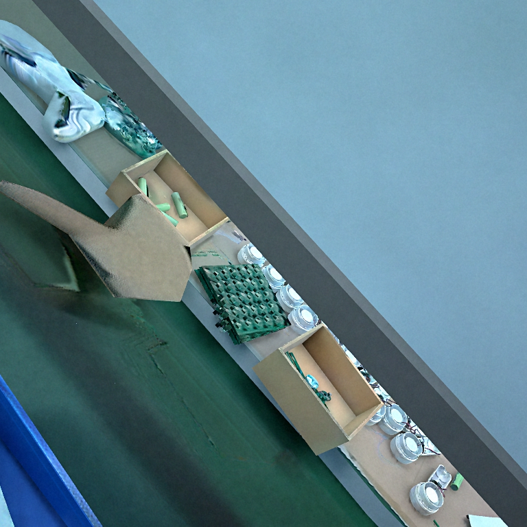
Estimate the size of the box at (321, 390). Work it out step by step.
Physical size: about 16.7 cm
Opposite edges: (286, 343), (354, 435)
Apparent size = sqrt((354 - 286)^2 + (435 - 343)^2) = 114 px
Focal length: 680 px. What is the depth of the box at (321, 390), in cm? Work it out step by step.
Distance from the camera = focal length * physical size / apparent size = 680 * 16.7 / 114 = 99.6 cm
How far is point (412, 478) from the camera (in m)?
1.100
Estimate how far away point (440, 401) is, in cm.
44.5
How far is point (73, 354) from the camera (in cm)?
90.7
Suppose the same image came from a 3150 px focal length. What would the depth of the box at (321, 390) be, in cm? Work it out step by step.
Distance from the camera = focal length * physical size / apparent size = 3150 * 16.7 / 114 = 461.4 cm
